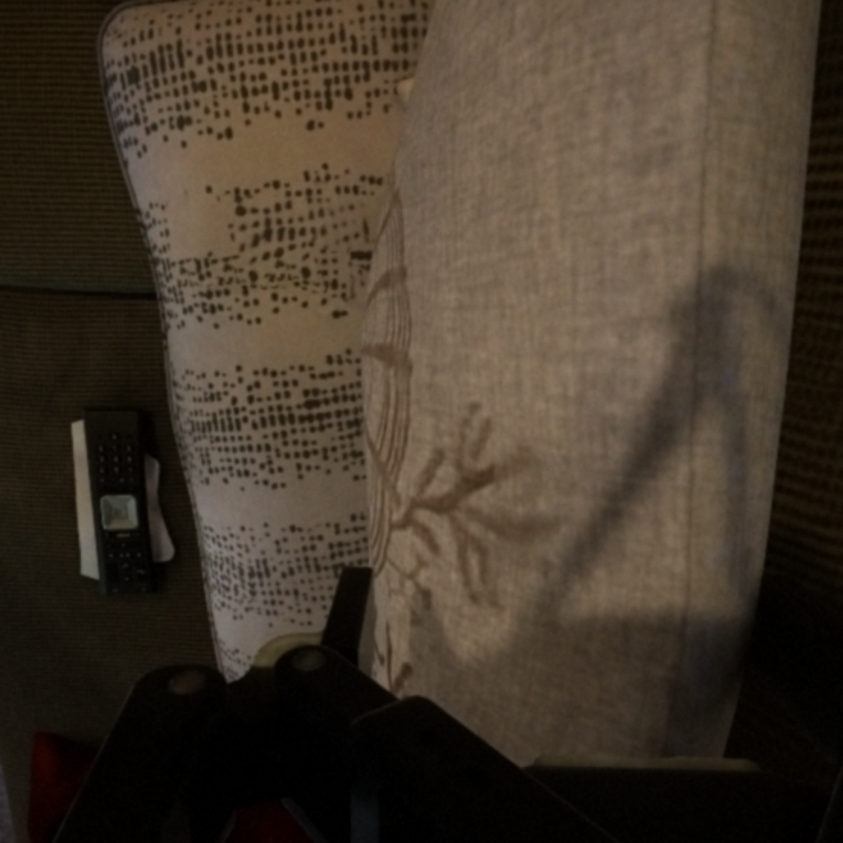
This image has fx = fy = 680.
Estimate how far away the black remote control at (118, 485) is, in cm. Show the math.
Actual span ~ 19.4 cm
Edges: (112, 407), (128, 594)
Span in the image = sqrt((128 - 112)**2 + (594 - 407)**2) = 188 px
Distance from the camera = focal length * actual span / span in the image = 680 * 19.4 / 188 = 70.2 cm
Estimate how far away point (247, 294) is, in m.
0.467
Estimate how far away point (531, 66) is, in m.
0.131
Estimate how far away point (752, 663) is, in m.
0.153
